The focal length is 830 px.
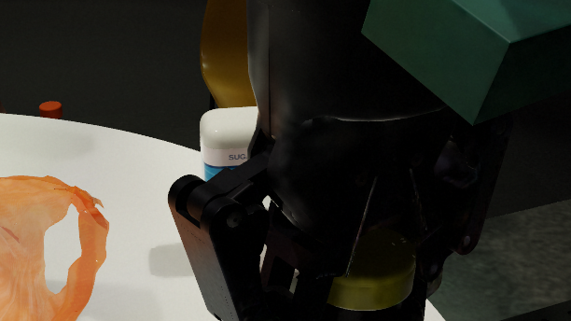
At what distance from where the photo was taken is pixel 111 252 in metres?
0.538

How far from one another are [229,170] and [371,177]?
0.048m

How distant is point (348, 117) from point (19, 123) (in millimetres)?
549

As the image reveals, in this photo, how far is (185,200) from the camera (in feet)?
0.873

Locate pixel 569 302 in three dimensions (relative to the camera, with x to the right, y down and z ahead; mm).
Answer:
(223, 112, 657)

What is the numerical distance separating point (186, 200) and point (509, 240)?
1.809 feet

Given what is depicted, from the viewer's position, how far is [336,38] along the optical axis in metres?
0.242

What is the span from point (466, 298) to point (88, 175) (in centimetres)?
31.9

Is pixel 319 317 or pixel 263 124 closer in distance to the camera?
pixel 263 124

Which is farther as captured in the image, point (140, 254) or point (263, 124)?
point (140, 254)

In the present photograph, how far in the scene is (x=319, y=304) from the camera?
29.2 cm

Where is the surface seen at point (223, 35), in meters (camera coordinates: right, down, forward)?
(-0.122, -0.243, 1.644)

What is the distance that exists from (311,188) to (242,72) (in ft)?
4.577

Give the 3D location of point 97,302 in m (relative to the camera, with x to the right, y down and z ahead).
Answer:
(-0.111, 0.084, 0.485)

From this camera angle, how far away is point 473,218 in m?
0.331

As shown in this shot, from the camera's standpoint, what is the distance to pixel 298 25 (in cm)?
24.6

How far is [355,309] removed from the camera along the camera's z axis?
0.297 metres

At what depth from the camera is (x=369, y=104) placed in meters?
0.249

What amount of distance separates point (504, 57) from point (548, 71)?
2.1 centimetres

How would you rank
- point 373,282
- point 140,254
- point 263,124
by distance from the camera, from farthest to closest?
point 140,254 > point 373,282 > point 263,124

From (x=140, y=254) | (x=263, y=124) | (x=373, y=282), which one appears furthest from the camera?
(x=140, y=254)

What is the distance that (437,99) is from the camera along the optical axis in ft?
0.838
